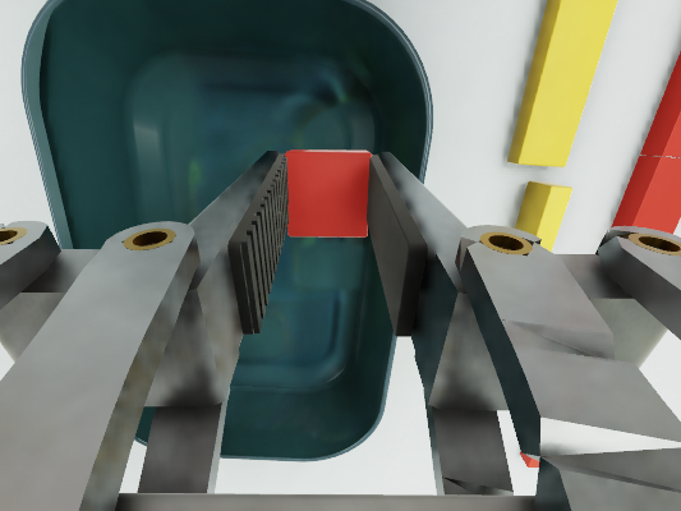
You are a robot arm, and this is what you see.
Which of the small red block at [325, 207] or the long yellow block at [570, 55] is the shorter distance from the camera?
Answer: the small red block
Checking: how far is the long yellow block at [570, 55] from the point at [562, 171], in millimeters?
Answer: approximately 63 mm
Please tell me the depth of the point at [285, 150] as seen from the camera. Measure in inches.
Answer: approximately 7.2 in
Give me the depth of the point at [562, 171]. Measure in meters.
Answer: approximately 0.198 m
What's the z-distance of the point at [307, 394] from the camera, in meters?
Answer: approximately 0.237 m
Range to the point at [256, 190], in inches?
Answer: approximately 2.8 in
